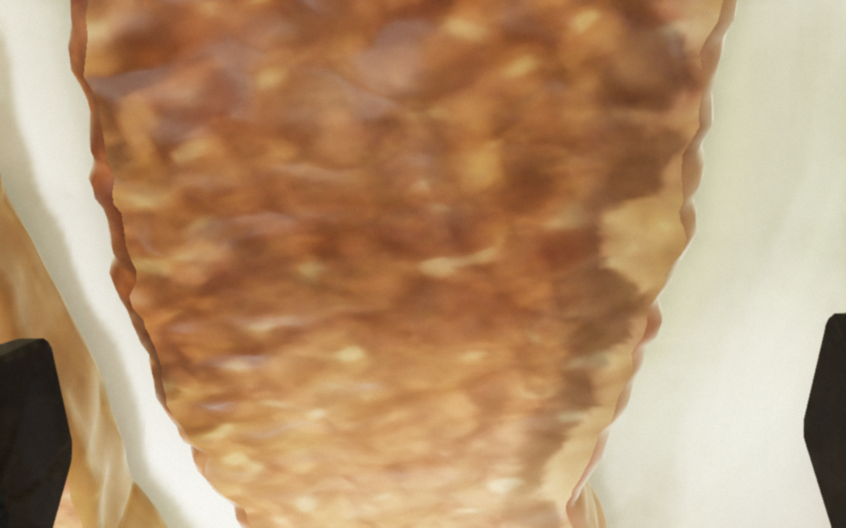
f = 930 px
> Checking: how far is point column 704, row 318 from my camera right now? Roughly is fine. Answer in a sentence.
The depth is 5 inches.
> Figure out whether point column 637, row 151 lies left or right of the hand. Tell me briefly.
Confirmed: right.
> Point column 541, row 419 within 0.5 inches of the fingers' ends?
no
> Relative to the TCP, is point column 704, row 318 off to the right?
yes
